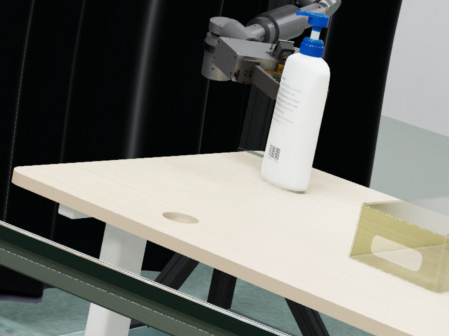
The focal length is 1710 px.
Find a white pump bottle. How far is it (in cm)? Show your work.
Location: (288, 161)
Opposite edges: (282, 188), (309, 56)
Span in pixels = √((309 - 282)² + (188 - 56)²) = 135 px
Real span ≈ 20.4 cm
Distance from the camera = focal length · real span / span in pixels = 1710 · 20.4 / 135 = 258.4 cm
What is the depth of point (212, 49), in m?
2.853
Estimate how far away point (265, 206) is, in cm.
248.0
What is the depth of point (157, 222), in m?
2.262
